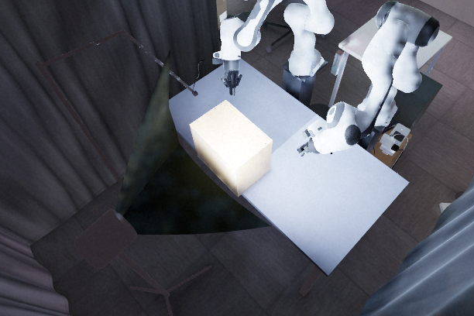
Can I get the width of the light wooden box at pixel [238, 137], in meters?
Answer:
~0.4 m.
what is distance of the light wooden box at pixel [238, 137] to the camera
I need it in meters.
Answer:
~1.4 m.
